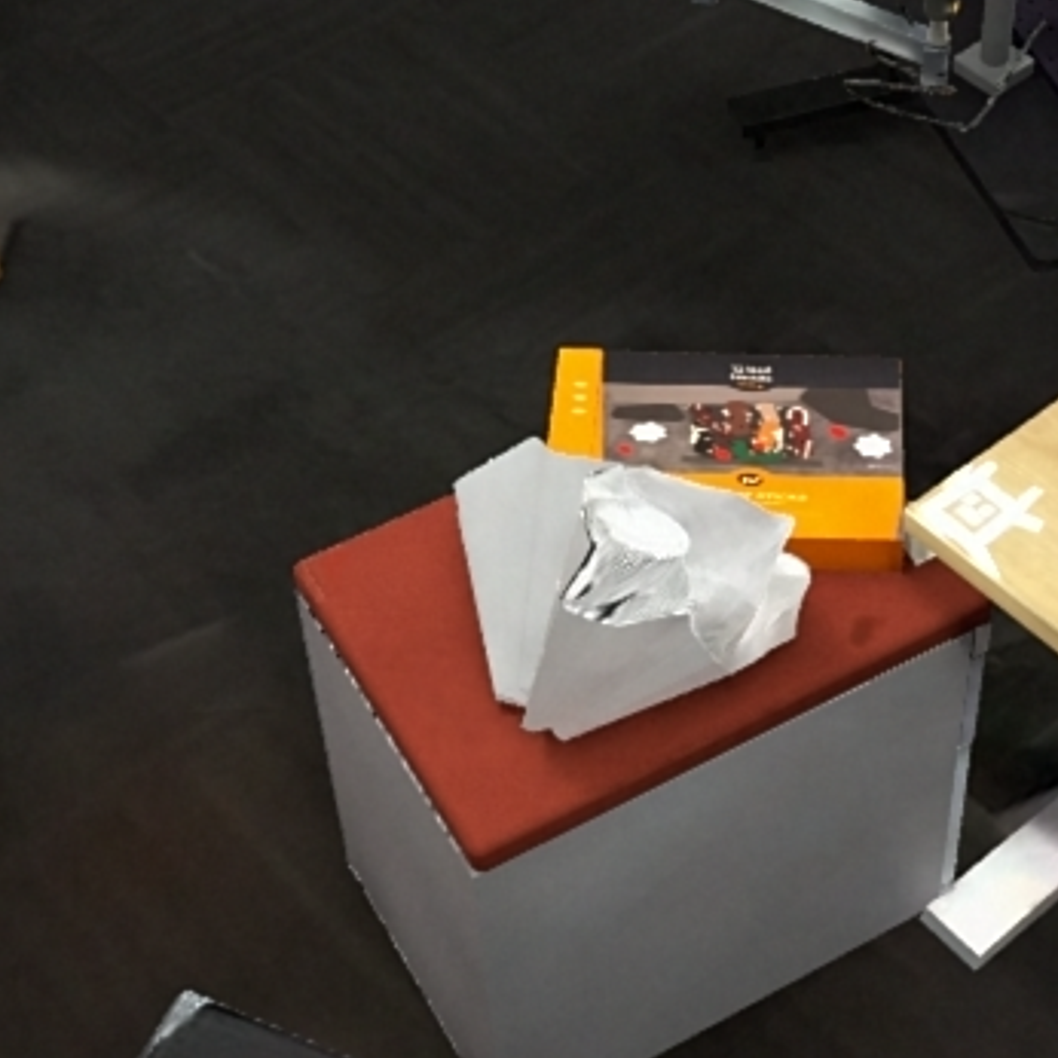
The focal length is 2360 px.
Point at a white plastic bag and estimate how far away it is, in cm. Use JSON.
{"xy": [640, 551], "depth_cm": 196.3}
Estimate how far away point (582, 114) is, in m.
3.659
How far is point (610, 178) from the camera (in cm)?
355.4
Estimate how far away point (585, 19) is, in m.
3.829
